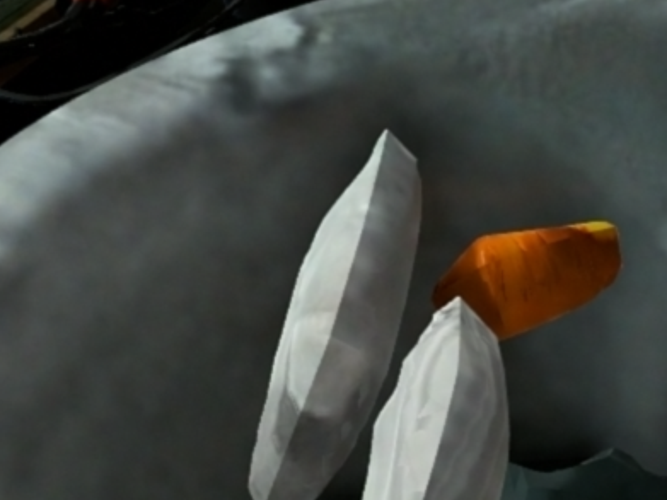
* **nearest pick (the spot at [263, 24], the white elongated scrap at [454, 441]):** white elongated scrap at [454, 441]
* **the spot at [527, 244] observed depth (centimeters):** 25.7
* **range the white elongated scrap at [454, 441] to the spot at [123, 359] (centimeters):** 12.0
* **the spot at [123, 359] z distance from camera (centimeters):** 27.3
